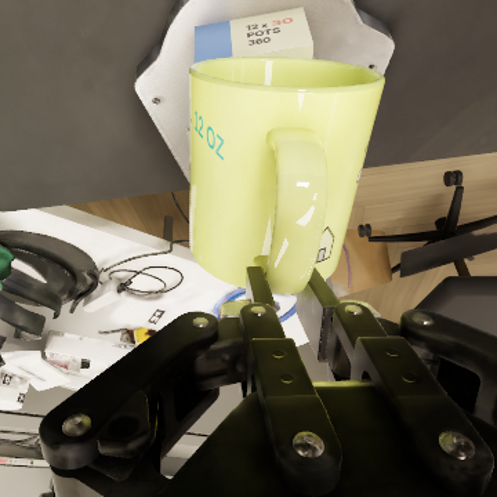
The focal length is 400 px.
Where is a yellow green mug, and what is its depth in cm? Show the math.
Position in the image: (271, 199)
Endpoints: (190, 176), (359, 176)
Span in pixels = 359 - 190 = 169 px
True span: about 7.7 cm
Depth = focal length * true span / span in pixels = 400 * 7.7 / 169 = 18.2 cm
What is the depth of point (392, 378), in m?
0.09
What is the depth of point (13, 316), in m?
0.62
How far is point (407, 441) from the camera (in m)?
0.08
